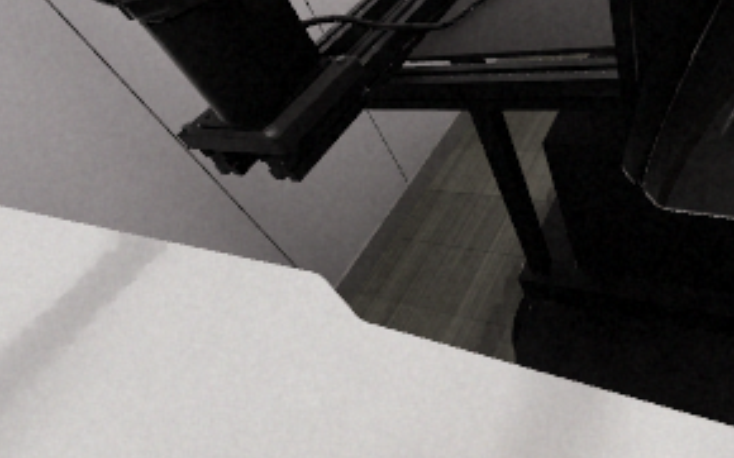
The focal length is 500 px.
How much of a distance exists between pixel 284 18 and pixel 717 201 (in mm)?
406

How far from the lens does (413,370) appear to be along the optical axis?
0.221 metres

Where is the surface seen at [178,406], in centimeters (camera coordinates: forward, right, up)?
(28.0, -8.3, -8.8)

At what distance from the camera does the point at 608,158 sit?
0.576 metres

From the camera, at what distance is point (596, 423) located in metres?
0.164

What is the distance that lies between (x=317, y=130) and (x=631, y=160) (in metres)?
0.381

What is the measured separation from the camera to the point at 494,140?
2.095 ft

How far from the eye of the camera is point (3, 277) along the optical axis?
476mm

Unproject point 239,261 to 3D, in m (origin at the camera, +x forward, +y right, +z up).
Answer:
(0.344, -0.068, -0.021)

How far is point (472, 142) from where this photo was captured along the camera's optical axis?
5.302ft

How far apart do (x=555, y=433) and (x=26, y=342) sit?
34.9 cm

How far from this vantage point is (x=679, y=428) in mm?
147

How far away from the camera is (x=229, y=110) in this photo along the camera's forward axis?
1.396 ft

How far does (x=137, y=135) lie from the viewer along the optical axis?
985 mm

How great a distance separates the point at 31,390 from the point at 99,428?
0.076m

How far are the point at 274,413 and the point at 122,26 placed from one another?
34.51 inches

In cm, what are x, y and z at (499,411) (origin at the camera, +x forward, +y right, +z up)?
(18.7, 5.6, -7.2)

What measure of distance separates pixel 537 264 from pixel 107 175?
723 millimetres
